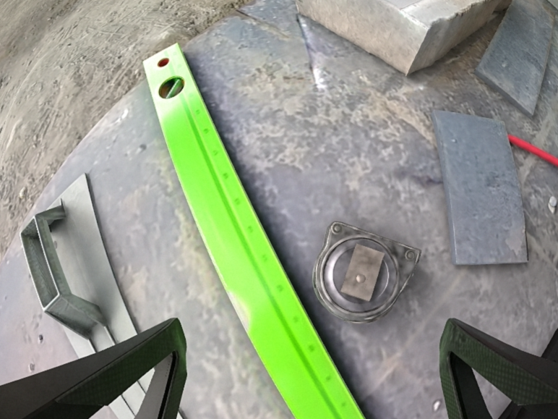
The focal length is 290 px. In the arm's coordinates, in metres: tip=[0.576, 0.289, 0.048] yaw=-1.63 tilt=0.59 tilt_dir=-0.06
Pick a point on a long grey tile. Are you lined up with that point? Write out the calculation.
Long grey tile: pixel (521, 62)
Where the gripper would land: (309, 311)
Error right in the picture ≈ 0.291 m
Error up in the picture ≈ 0.305 m
Picture right, in the arm's axes = (cos(yaw), sin(yaw)) = (cos(-1.63), sin(-1.63)) = (-0.059, -0.998)
Picture up, in the arm's axes = (-sin(yaw), cos(yaw)) = (0.998, -0.059)
Move = error right × picture right + error up × picture up = 0.291 × (-0.059, -0.998) + 0.305 × (0.998, -0.059) = (0.287, -0.308) m
New position = tip + move = (0.576, 0.289) + (0.287, -0.308) = (0.863, -0.019) m
Length of the move = √(0.287² + (-0.308)²) = 0.421 m
Lined up (within 0.02 m)? 0.421 ≥ 0.02, so no
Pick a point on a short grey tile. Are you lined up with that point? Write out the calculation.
Short grey tile: pixel (493, 233)
Where the gripper would land: (309, 311)
Error right in the picture ≈ 0.170 m
Error up in the picture ≈ 0.063 m
Picture right, in the arm's axes = (cos(yaw), sin(yaw)) = (cos(-1.63), sin(-1.63)) = (-0.059, -0.998)
Picture up, in the arm's axes = (-sin(yaw), cos(yaw)) = (0.998, -0.059)
Move = error right × picture right + error up × picture up = 0.170 × (-0.059, -0.998) + 0.063 × (0.998, -0.059) = (0.053, -0.173) m
New position = tip + move = (0.576, 0.289) + (0.053, -0.173) = (0.629, 0.116) m
Length of the move = √(0.053² + (-0.173)²) = 0.181 m
Lined up (within 0.02 m)? 0.181 ≥ 0.02, so no
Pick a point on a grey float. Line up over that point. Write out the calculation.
Grey float: pixel (83, 294)
Where the gripper would land: (309, 311)
Error right in the picture ≈ -0.224 m
Error up in the picture ≈ 0.002 m
Picture right, in the arm's axes = (cos(yaw), sin(yaw)) = (cos(-1.63), sin(-1.63)) = (-0.059, -0.998)
Picture up, in the arm's axes = (-sin(yaw), cos(yaw)) = (0.998, -0.059)
Move = error right × picture right + error up × picture up = -0.224 × (-0.059, -0.998) + 0.002 × (0.998, -0.059) = (0.015, 0.223) m
New position = tip + move = (0.576, 0.289) + (0.015, 0.223) = (0.591, 0.512) m
Length of the move = √(0.015² + 0.223²) = 0.224 m
Already lined up (within 0.02 m)? 0.224 ≥ 0.02, so no
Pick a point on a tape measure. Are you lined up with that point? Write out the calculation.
Tape measure: pixel (352, 276)
Where the gripper would land: (309, 311)
Error right in the picture ≈ 0.028 m
Error up in the picture ≈ 0.027 m
Picture right, in the arm's axes = (cos(yaw), sin(yaw)) = (cos(-1.63), sin(-1.63)) = (-0.059, -0.998)
Picture up, in the arm's axes = (-sin(yaw), cos(yaw)) = (0.998, -0.059)
Move = error right × picture right + error up × picture up = 0.028 × (-0.059, -0.998) + 0.027 × (0.998, -0.059) = (0.025, -0.030) m
New position = tip + move = (0.576, 0.289) + (0.025, -0.030) = (0.601, 0.259) m
Length of the move = √(0.025² + (-0.030)²) = 0.039 m
Lined up (within 0.02 m)? 0.039 ≥ 0.02, so no
